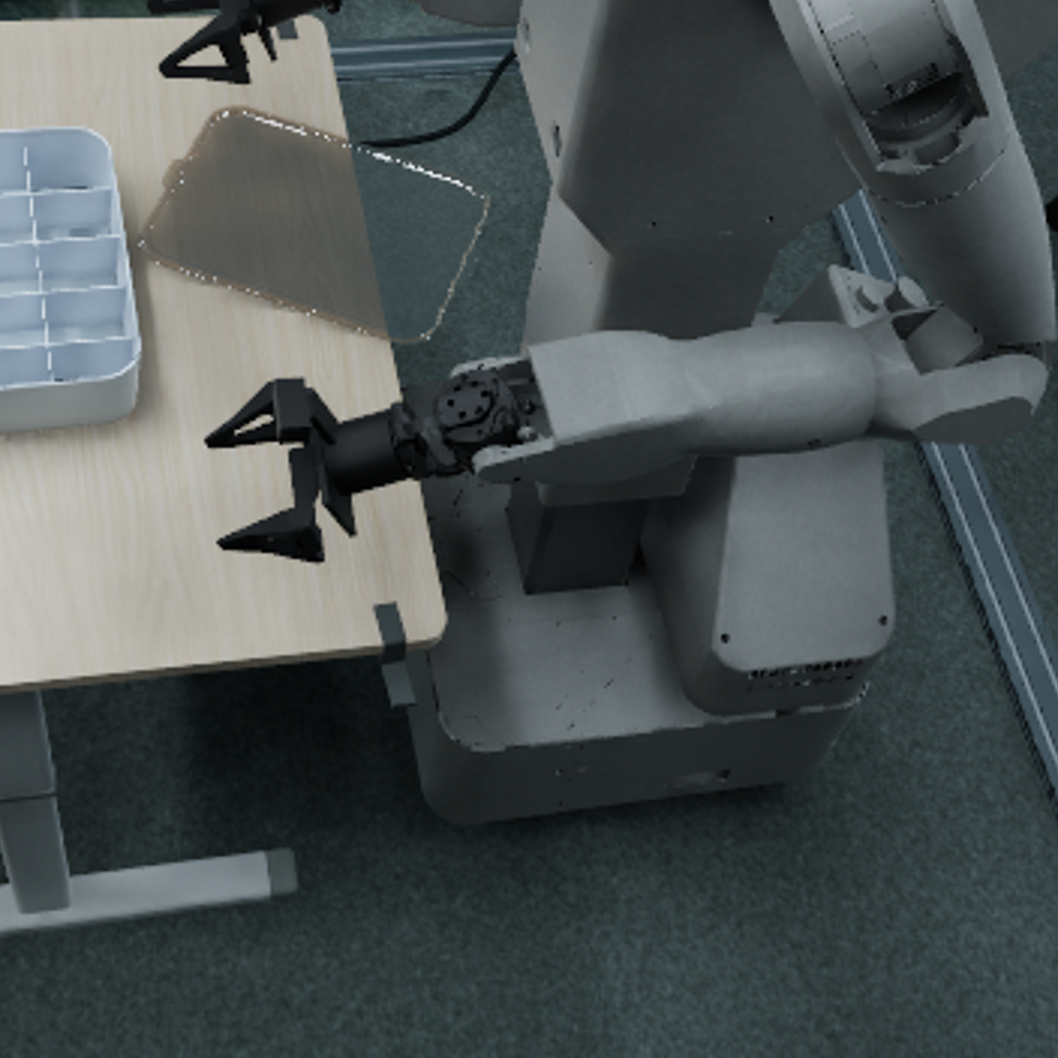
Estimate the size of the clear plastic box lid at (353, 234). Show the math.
True size ≈ 32.2 cm
Edge pixels: (165, 172), (468, 273)
Size in the image = √((468 − 165)² + (273 − 172)²) = 319 px
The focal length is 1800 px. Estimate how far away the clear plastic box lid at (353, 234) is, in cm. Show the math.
Distance from the camera = focal length × true size ÷ size in the image = 1800 × 32.2 ÷ 319 = 181.7 cm
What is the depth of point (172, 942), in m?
2.010
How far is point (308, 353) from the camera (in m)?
1.727
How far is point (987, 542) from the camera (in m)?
2.467
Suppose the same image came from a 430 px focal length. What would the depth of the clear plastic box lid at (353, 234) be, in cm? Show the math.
Distance from the camera = focal length × true size ÷ size in the image = 430 × 32.2 ÷ 319 = 43.4 cm
